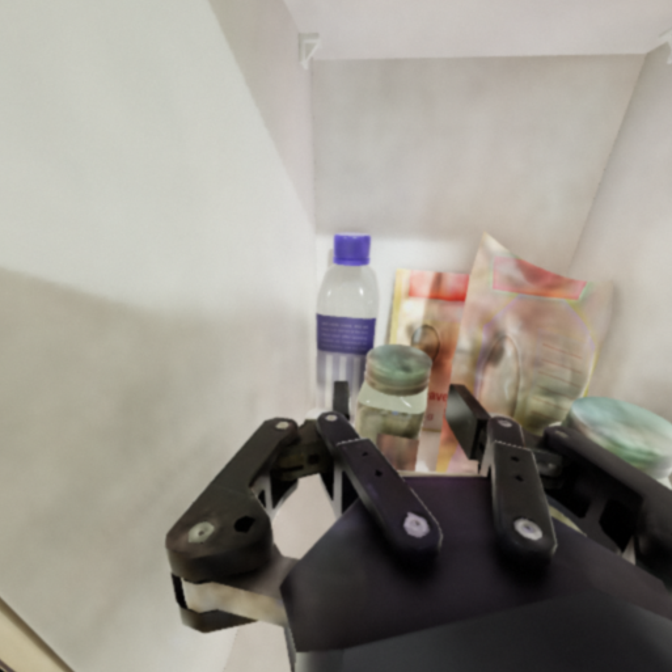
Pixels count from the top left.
From where the picture was taken, the spot at pixel (62,482) is about 2.4in away.
The distance from the camera to the spot at pixel (637,592) is 2.2in.
The direct distance between the spot at pixel (282,265) and the spot at pixel (62,482) works out to 6.1in.
The spot at pixel (402,446) is at a depth of 7.4in.
The real-world distance between the spot at pixel (402,446) and the spot at pixel (552,404) is approximately 4.1in.
The distance from the camera to the spot at pixel (552,404) exceeds that to the spot at pixel (249,536) by 5.1in.
